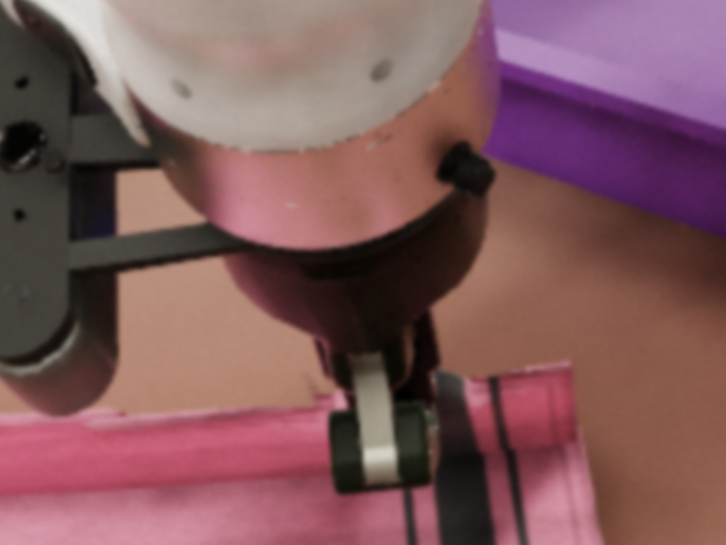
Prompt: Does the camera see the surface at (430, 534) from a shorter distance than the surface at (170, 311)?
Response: Yes

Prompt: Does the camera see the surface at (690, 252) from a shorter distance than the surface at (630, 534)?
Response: No

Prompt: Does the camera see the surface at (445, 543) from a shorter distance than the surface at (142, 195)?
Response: Yes

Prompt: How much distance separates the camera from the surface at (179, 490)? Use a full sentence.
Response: From the viewpoint of this photo, the surface at (179, 490) is 770 mm away.

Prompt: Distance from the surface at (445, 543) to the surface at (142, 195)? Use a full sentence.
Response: Between the surface at (142, 195) and the surface at (445, 543), the distance is 299 mm.

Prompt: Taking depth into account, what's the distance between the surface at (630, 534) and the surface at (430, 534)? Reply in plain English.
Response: Straight-line distance, the surface at (630, 534) to the surface at (430, 534): 69 mm.

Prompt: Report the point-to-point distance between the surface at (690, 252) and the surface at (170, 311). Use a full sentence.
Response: A straight line from the surface at (690, 252) to the surface at (170, 311) would be 216 mm long.

